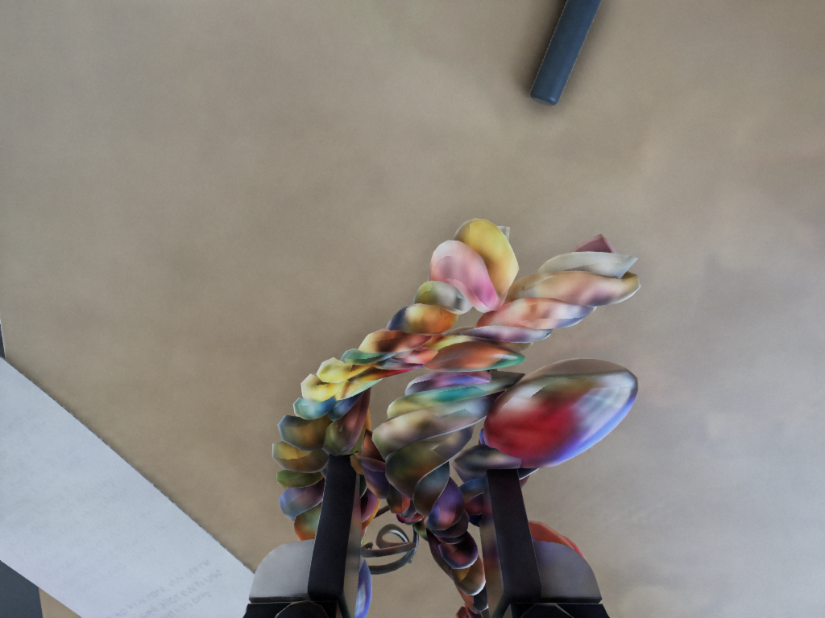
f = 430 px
Operator: If the gripper moves 4 inches in the direction it points, is it still short of the pen, or not? (Y/N)
Robot: N
Operator: Is the target, the pen, left or right of where the fingers are?
Robot: Right
